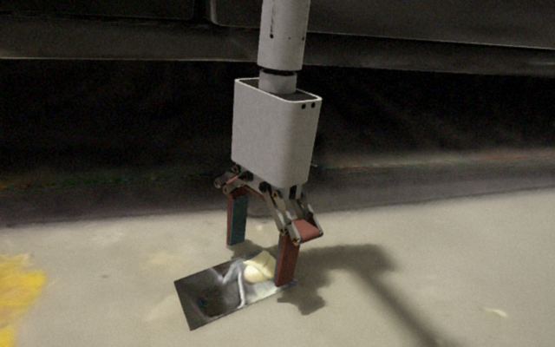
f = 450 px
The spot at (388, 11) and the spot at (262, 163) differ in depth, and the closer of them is the spot at (262, 163).
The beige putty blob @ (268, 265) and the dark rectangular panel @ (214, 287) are 7 centimetres apart.
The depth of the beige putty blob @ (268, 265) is 49 centimetres.
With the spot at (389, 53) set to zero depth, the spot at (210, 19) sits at -11 centimetres.
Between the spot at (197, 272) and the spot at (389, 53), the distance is 38 centimetres.
